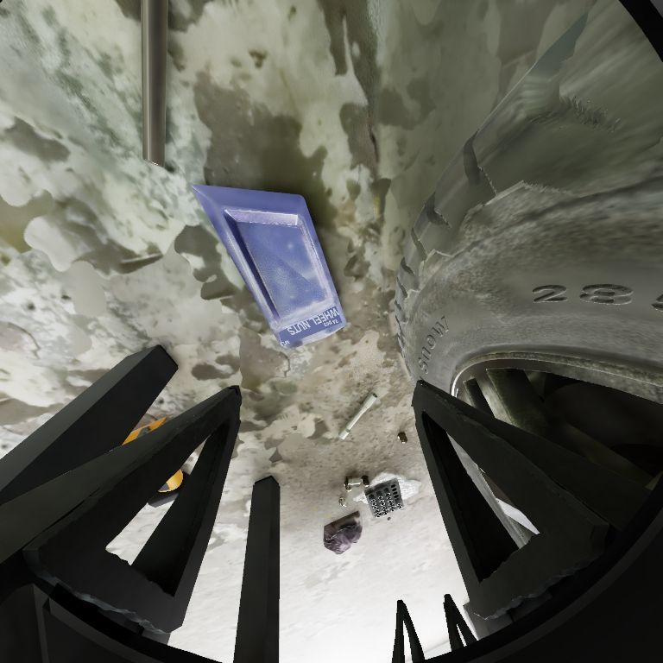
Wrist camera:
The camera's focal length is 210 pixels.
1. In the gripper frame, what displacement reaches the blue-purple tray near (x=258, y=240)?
The TCP reaches the blue-purple tray near (x=258, y=240) after a tool-frame translation of 10.5 centimetres to the left, 4.2 centimetres up and 28.5 centimetres forward.
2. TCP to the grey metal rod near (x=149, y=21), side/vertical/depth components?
Approximately 17.6 centimetres to the left, 24.8 centimetres up and 26.9 centimetres forward.
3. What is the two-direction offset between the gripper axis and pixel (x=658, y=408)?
28.5 centimetres to the right and 7.1 centimetres down.
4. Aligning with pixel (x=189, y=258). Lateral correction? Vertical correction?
Correction is 21.4 centimetres to the left and 1.7 centimetres up.
